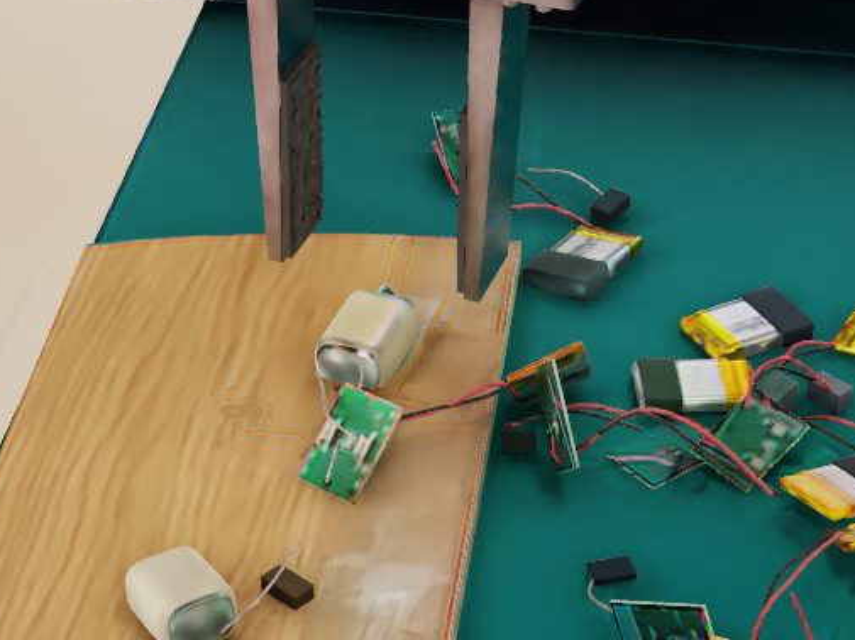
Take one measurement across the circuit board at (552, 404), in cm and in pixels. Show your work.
True size ≈ 2.7 cm
Opposite edges: (543, 364), (567, 470)
Apparent size = √((567 − 543)² + (470 − 364)²) = 109 px
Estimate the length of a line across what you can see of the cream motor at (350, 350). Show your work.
True size ≈ 2.1 cm
Opposite edges: (323, 334), (392, 375)
Apparent size = √((392 − 323)² + (375 − 334)²) = 80 px
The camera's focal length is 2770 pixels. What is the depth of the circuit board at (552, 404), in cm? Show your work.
Distance = focal length × true size ÷ apparent size = 2770 × 2.7 ÷ 109 = 68.6 cm
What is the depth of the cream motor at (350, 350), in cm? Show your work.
Distance = focal length × true size ÷ apparent size = 2770 × 2.1 ÷ 80 = 72.7 cm
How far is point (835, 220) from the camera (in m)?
0.79
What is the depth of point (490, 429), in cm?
69.8
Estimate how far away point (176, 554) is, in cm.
63.1
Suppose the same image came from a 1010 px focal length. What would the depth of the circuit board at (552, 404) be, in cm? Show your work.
Distance = focal length × true size ÷ apparent size = 1010 × 2.7 ÷ 109 = 25.0 cm
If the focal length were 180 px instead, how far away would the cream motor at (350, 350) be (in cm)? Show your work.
Distance = focal length × true size ÷ apparent size = 180 × 2.1 ÷ 80 = 4.7 cm
